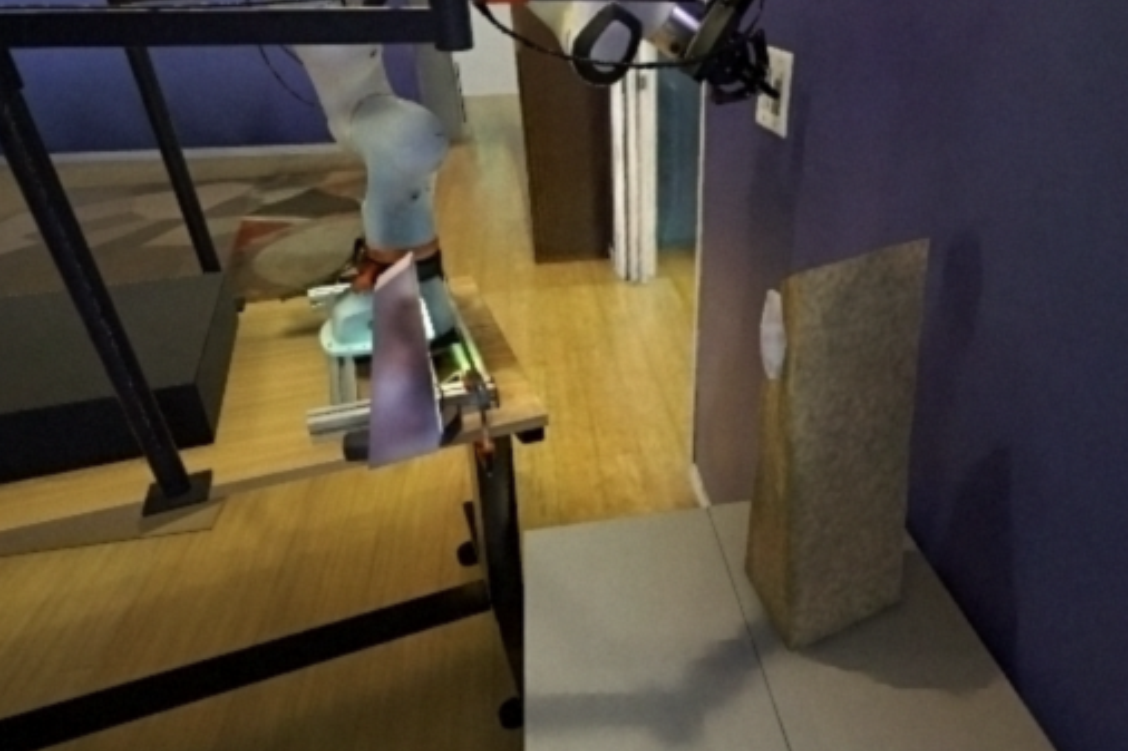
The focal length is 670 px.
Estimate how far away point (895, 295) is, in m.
0.579
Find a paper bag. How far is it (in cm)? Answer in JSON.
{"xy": [799, 520], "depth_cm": 61.1}
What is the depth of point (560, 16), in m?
1.018
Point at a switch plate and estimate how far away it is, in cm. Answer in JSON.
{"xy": [779, 59], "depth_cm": 107.1}
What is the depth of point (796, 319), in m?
0.548
